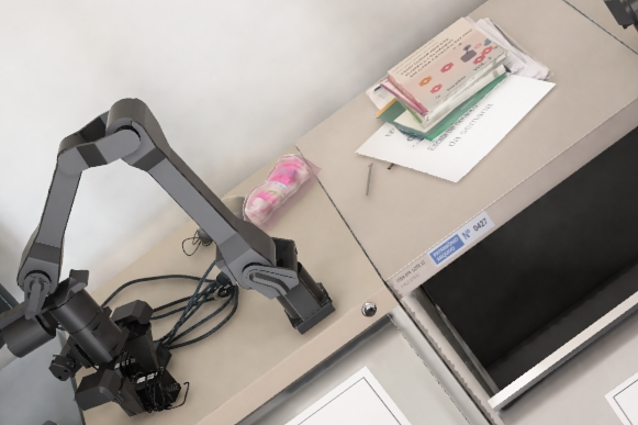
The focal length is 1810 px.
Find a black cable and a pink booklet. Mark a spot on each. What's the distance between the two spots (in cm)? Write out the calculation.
Black cable: pixel (222, 295), depth ≈ 266.7 cm
Pink booklet: pixel (438, 81), depth ≈ 278.9 cm
Difference across the image ≈ 45.6 cm
Depth difference = 278.9 - 266.7 = 12.2 cm
Straight-line distance = √(difference across the image² + depth difference²) = √(45.6² + 12.2²) = 47.2 cm
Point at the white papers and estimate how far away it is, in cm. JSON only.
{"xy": [515, 48], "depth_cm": 280.3}
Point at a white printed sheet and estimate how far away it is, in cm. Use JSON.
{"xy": [425, 155], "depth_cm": 269.2}
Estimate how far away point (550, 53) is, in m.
2.733
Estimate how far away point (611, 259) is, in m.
2.769
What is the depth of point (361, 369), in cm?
250.8
